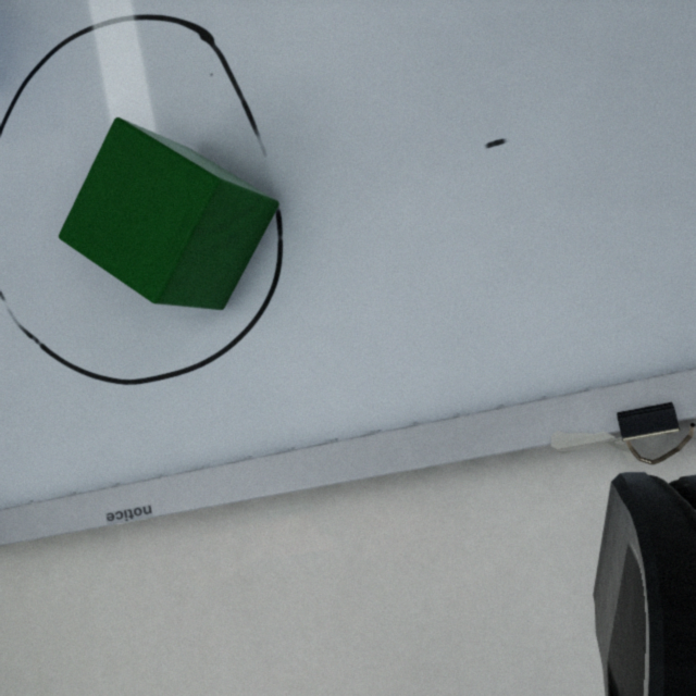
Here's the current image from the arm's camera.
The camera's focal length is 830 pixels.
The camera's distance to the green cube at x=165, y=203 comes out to 0.280 m.
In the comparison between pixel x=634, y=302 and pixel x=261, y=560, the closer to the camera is pixel x=634, y=302.
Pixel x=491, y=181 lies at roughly 0.291 m from the camera.
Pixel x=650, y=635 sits 0.073 m from the camera.
